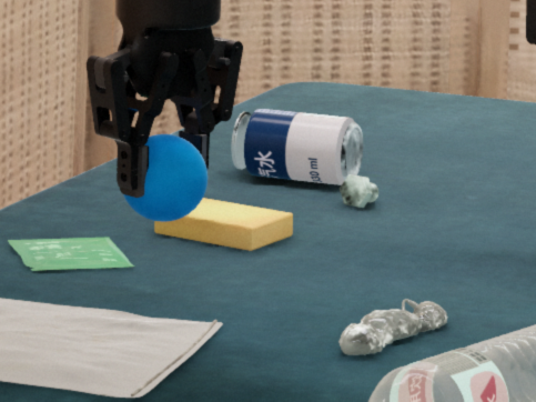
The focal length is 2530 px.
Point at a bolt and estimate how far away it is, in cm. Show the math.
Location: (355, 194)
Edge pixels: (339, 188), (378, 194)
Size in pixels = √((378 - 339)² + (194 - 188)²) = 39 px
True size ≈ 3.7 cm
Distance = focal length × true size / size in pixels = 2530 × 3.7 / 39 = 240.0 cm
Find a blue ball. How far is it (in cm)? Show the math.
Location: (165, 177)
Edge pixels: (153, 220), (186, 141)
Size in pixels = √((186 - 153)² + (220 - 141)²) = 86 px
True size ≈ 6.1 cm
Distance = focal length × true size / size in pixels = 2530 × 6.1 / 86 = 179.5 cm
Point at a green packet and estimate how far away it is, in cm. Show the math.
Location: (53, 253)
Edge pixels: (21, 255), (120, 251)
Size in pixels = √((120 - 21)² + (255 - 251)²) = 99 px
True size ≈ 8.1 cm
Distance = focal length × true size / size in pixels = 2530 × 8.1 / 99 = 207.0 cm
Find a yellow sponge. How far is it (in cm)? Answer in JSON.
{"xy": [245, 232], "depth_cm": 209.7}
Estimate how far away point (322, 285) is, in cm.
199.9
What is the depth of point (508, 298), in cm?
198.4
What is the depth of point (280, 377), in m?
1.75
